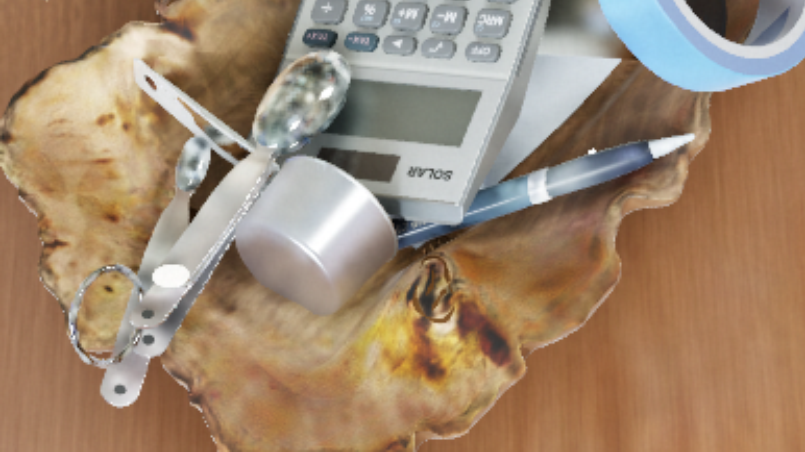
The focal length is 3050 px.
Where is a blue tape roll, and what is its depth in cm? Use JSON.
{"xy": [705, 59], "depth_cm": 101.5}
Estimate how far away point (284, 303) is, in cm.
106.3
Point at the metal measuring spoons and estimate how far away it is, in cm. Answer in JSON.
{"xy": [163, 300], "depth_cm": 101.7}
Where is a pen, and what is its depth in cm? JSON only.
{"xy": [574, 171], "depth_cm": 106.7}
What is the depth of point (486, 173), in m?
1.070
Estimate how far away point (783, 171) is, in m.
1.113
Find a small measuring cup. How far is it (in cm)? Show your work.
Location: (332, 240)
Edges: (256, 200), (377, 271)
Apparent size = sqrt((377 - 256)^2 + (271 - 200)^2) = 140 px
True size ≈ 4.8 cm
Distance from the camera = focal length * true size / apparent size = 3050 * 4.8 / 140 = 104.6 cm
